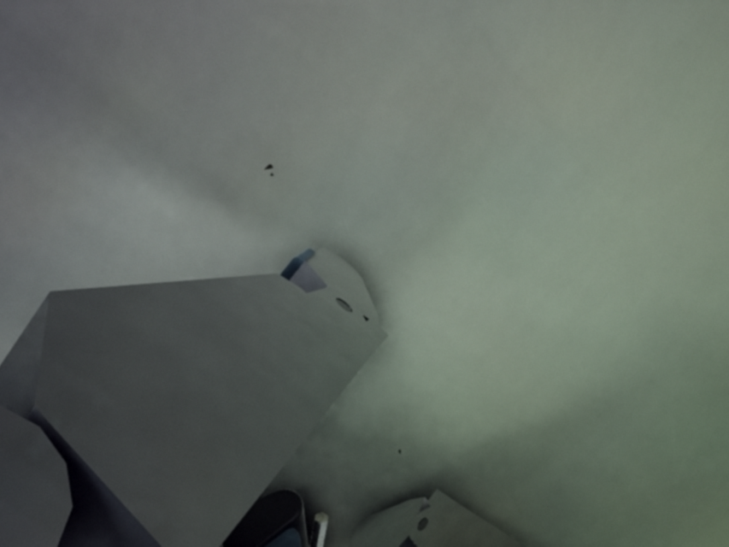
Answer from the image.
Question: Report the depth value at pixel [73, 288]. Use metres.
Answer: 0.121

Question: Report the depth value at pixel [700, 240]. Use metres.
Answer: 0.104

Question: Report the depth value at pixel [595, 209]. Use metres.
Answer: 0.105

Question: Report the depth value at pixel [653, 222]. Use metres.
Answer: 0.104

Question: Report the depth value at pixel [381, 546]. Use metres.
Answer: 0.114

Question: Report the depth value at pixel [136, 114]. Use metres.
Answer: 0.108

Question: What distance separates pixel [704, 189] from the camera in metres?
Answer: 0.101

Question: Kindly provide the distance between pixel [381, 546] and pixel [704, 189]. Use metres.
Answer: 0.141

